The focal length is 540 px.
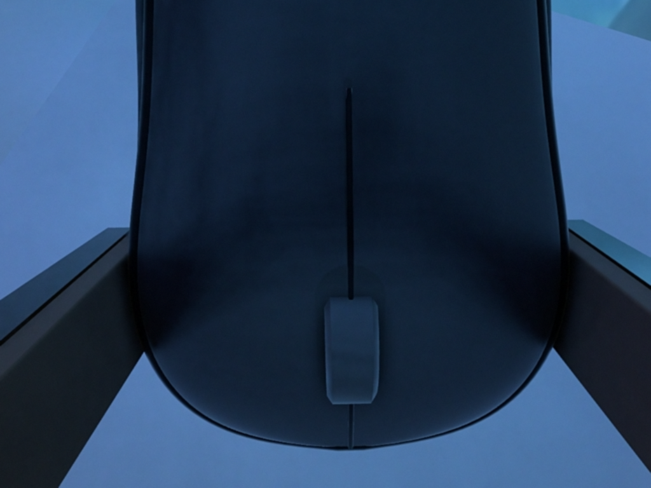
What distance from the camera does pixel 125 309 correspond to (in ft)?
0.23

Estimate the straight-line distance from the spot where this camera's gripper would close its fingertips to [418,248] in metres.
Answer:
0.02

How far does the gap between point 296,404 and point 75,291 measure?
0.101ft

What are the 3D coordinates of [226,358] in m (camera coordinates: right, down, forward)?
(-0.012, 0.014, 0.068)

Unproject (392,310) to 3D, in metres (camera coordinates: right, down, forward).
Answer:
(0.008, 0.008, 0.064)

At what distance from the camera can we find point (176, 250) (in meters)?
0.06

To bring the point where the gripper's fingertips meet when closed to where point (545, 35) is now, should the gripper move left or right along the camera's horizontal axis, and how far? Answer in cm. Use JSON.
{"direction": "right", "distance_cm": 2.2}

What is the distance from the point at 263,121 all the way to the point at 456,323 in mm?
33

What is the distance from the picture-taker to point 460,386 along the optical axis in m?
0.07

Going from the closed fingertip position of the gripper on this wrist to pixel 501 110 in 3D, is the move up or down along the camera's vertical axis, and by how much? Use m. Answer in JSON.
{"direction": "up", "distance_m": 0.019}

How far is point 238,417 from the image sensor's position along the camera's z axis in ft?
0.25

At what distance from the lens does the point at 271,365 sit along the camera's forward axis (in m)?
0.07

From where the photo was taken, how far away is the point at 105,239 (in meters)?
0.08

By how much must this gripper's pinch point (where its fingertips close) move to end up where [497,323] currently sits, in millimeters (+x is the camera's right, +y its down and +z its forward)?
(18, 5, -16)

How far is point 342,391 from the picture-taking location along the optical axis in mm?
64

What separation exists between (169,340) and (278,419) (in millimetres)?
18

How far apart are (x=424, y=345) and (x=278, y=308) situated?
1.8cm

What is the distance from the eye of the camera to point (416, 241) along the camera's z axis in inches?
2.38

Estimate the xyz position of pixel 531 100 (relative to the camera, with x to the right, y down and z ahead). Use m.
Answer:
(0.023, -0.016, 0.060)

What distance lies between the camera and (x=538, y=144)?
62mm

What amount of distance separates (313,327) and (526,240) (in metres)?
0.03
